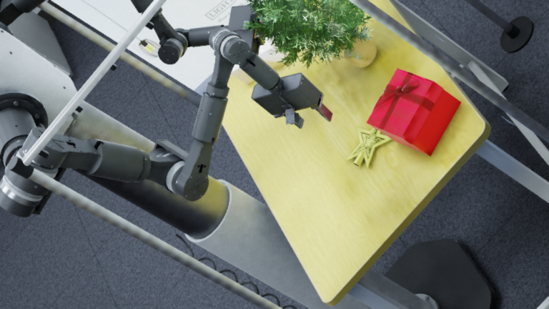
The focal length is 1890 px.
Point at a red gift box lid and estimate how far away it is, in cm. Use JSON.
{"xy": [412, 99], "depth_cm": 442.7}
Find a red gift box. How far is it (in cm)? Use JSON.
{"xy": [427, 146], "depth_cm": 444.0}
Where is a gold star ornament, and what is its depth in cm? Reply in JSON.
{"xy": [375, 132], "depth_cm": 463.7}
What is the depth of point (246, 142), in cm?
503.5
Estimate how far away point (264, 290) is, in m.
5.949
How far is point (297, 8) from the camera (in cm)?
456.8
